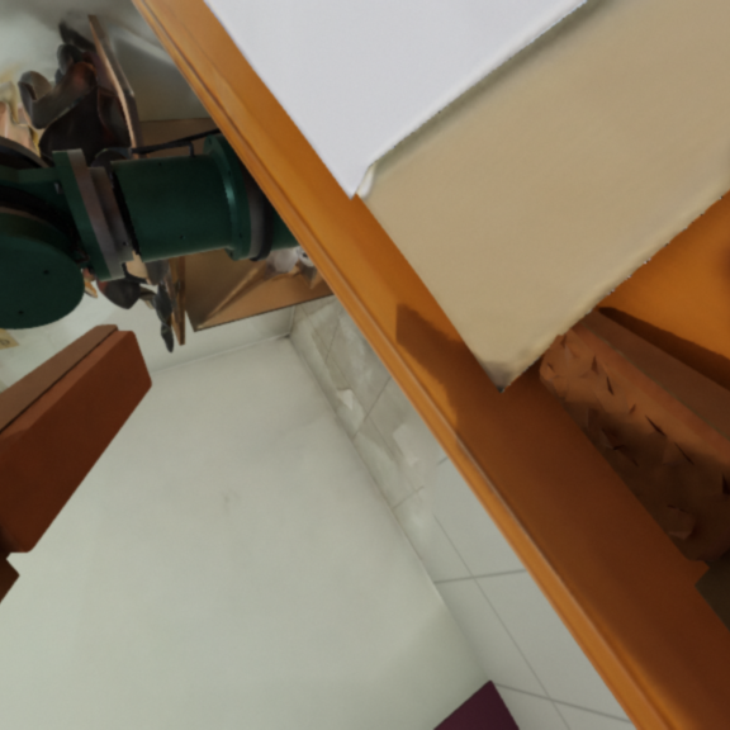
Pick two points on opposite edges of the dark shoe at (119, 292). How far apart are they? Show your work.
Real size ~ 11.8 cm
Opposite edges: (100, 291), (140, 295)
Size in the image = sqrt((140 - 100)**2 + (295 - 291)**2) = 40 px
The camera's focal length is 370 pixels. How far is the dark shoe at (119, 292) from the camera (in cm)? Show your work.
Depth = focal length * real size / size in the image = 370 * 11.8 / 40 = 109.2 cm
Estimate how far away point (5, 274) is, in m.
0.308
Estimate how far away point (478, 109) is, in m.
0.064
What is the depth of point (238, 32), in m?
0.140
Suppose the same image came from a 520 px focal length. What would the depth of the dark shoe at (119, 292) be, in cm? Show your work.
Depth = focal length * real size / size in the image = 520 * 11.8 / 40 = 153.4 cm
